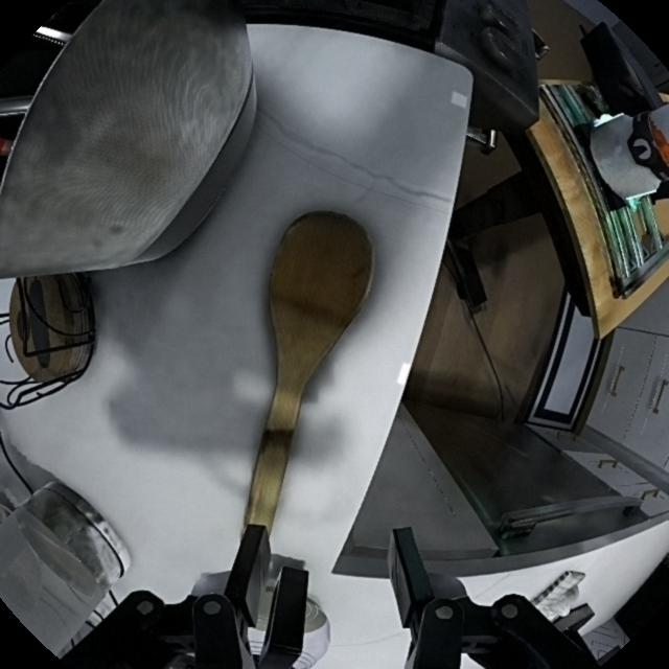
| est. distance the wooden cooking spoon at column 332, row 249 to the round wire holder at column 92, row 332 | 20.1 cm. |
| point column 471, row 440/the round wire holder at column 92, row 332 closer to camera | The round wire holder at column 92, row 332. |
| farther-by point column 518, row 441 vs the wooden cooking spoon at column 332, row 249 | 65.9 cm. |
